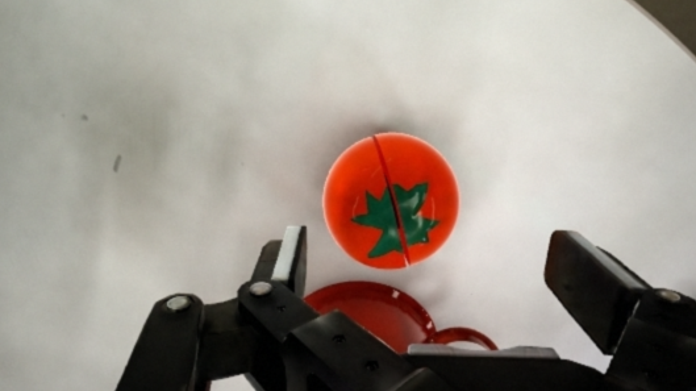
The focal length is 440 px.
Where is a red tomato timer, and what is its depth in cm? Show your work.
Pixel: (417, 200)
Endpoints: (330, 231), (452, 170)
Span in the image = √((452 - 330)² + (231 - 170)²) = 136 px
Real span ≈ 5.6 cm
Depth = focal length × real span / span in the image = 440 × 5.6 / 136 = 18.1 cm
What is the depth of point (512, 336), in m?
0.245
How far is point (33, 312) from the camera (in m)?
0.242
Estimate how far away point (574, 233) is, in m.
0.143
